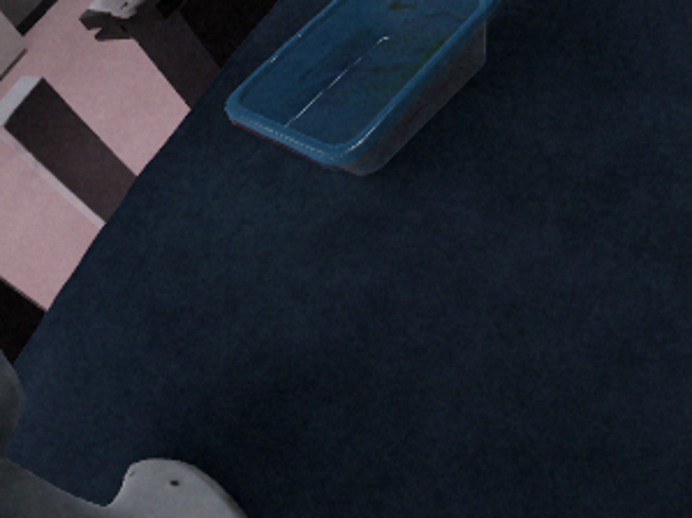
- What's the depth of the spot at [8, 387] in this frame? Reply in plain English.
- The spot at [8, 387] has a depth from the camera of 21.0 centimeters.
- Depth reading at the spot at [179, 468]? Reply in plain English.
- The distance between the lens and the spot at [179, 468] is 27.9 centimeters.
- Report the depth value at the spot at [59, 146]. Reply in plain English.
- Seen from the camera, the spot at [59, 146] lies at a depth of 66.3 centimeters.
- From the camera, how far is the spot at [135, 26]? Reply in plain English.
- In this image, the depth of the spot at [135, 26] is roughly 69.4 centimeters.
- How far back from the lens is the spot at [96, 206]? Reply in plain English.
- Looking through the camera, the spot at [96, 206] is about 72.8 centimeters away.
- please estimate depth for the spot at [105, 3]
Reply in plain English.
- Measured from the camera, the spot at [105, 3] is 68.7 centimeters away.
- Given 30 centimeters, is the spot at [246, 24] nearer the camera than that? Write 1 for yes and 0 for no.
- 0
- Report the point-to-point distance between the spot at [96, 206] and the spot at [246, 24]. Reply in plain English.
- The 3D distance between the spot at [96, 206] and the spot at [246, 24] comes to 31.3 centimeters.
